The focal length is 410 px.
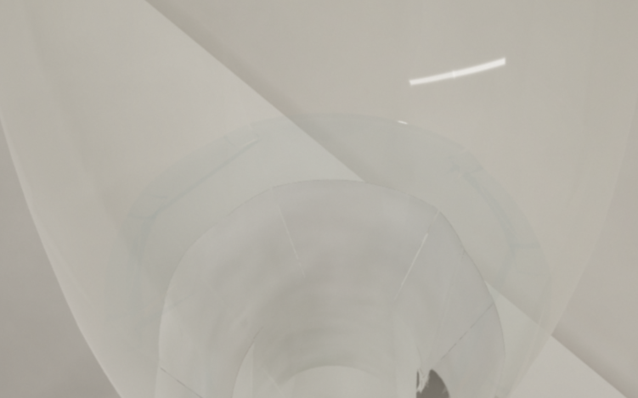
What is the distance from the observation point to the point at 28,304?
18.1cm

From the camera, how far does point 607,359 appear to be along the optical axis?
312mm

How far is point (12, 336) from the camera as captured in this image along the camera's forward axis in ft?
0.563

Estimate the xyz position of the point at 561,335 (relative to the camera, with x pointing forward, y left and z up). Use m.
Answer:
(0.323, -0.200, -0.113)

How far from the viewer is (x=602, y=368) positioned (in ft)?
1.048

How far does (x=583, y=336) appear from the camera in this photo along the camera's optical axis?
0.313m

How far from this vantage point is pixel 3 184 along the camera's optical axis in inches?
8.15

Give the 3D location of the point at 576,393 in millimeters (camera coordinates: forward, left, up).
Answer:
(277, -183, -138)

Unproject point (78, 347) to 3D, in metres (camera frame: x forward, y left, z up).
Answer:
(0.178, 0.101, -0.063)

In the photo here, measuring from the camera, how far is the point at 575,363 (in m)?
0.294

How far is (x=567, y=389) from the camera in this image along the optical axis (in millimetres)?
275

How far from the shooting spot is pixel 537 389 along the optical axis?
265 mm
